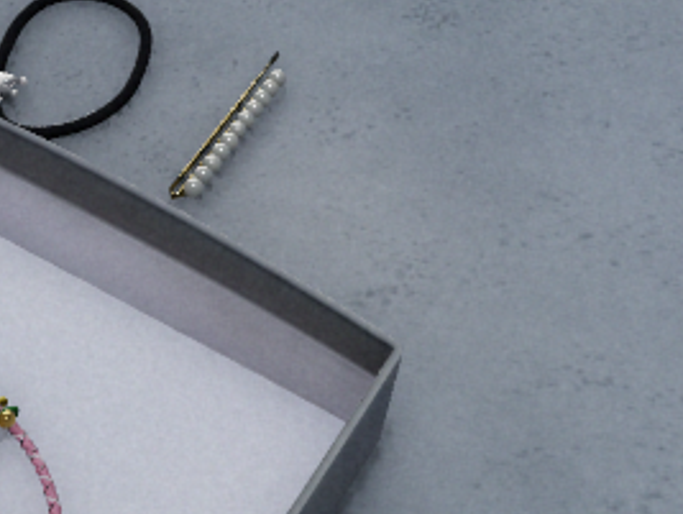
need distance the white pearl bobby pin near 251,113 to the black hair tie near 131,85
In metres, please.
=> Straight line: 0.038 m.
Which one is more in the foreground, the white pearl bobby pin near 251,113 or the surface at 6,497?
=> The surface at 6,497 is closer to the camera.
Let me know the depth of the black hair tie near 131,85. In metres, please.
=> 0.369 m or so.
